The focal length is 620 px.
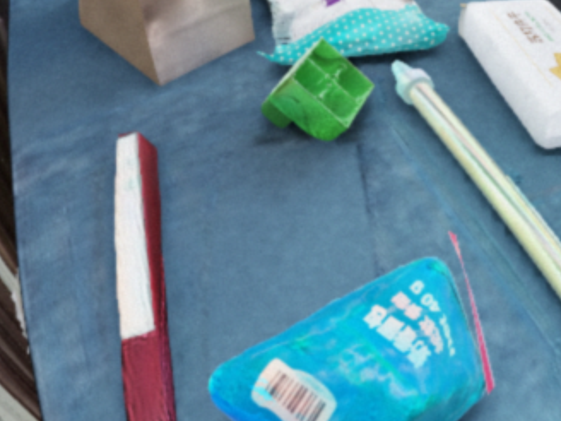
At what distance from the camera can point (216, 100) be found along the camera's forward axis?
1.881ft

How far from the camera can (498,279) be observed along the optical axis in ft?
1.313

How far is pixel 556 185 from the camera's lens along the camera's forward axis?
45.4 cm

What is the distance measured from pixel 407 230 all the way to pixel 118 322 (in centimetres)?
21.3

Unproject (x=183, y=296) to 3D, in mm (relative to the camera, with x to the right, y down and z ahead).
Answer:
(-67, 58, 425)

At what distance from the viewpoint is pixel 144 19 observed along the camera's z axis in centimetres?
54.7

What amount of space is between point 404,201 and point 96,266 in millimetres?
235

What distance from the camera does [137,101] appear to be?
0.590 metres

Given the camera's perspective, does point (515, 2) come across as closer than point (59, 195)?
No

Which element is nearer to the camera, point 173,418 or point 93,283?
point 173,418

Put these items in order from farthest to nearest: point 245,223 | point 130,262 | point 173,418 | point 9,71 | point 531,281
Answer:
point 9,71 > point 245,223 > point 130,262 > point 531,281 > point 173,418

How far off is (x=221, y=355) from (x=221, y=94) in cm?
27.4

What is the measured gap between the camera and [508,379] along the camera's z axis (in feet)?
1.146

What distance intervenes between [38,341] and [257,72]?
1.049 ft

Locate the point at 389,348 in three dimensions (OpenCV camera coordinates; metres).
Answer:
(0.051, 0.065, 0.286)

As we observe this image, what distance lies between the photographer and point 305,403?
28.5 centimetres

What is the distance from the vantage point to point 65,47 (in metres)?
0.692

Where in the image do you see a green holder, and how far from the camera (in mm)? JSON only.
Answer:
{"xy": [332, 101], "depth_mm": 522}
